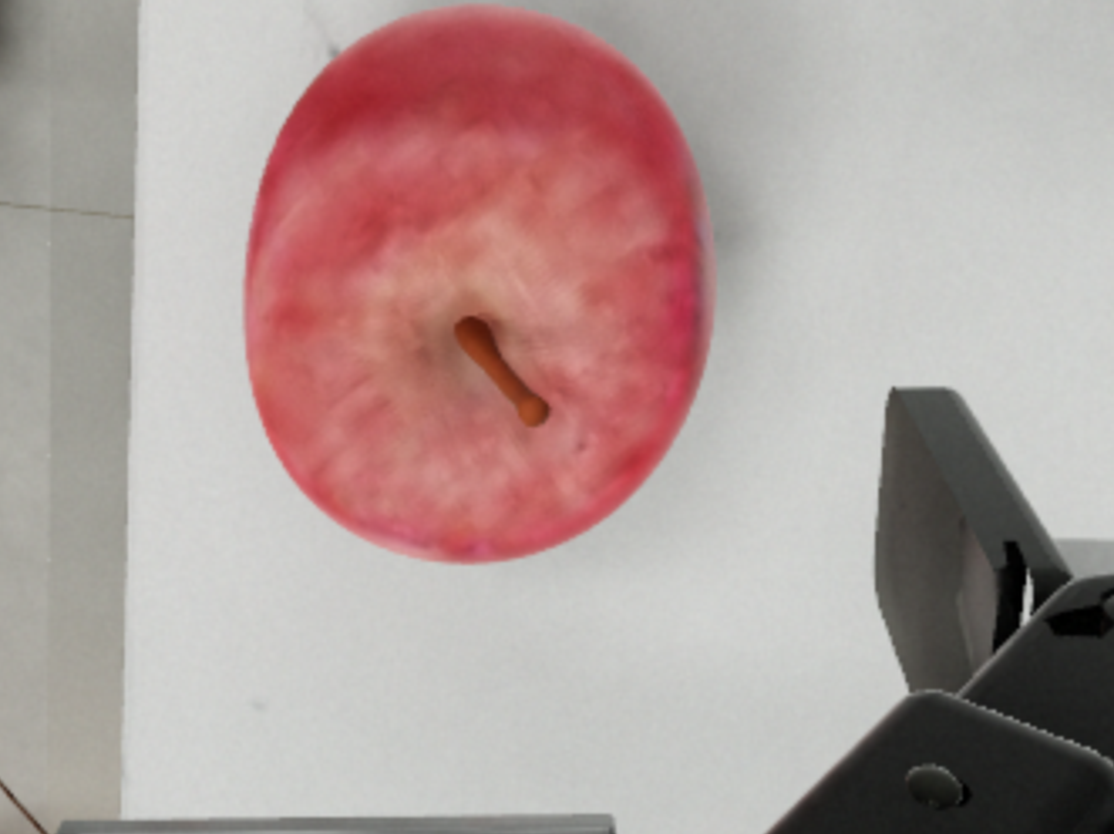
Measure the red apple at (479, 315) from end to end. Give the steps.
True size: about 7.5 cm
Endpoints: (479, 4), (479, 564)
Size in pixels = 564 - 4 = 560 px
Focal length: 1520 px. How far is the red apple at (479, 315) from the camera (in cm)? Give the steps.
Depth = focal length * true size / size in pixels = 1520 * 7.5 / 560 = 20.4 cm
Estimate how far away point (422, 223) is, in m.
0.19
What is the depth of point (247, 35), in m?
0.24
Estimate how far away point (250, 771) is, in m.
0.29
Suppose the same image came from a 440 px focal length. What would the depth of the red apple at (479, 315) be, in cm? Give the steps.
Depth = focal length * true size / size in pixels = 440 * 7.5 / 560 = 5.9 cm
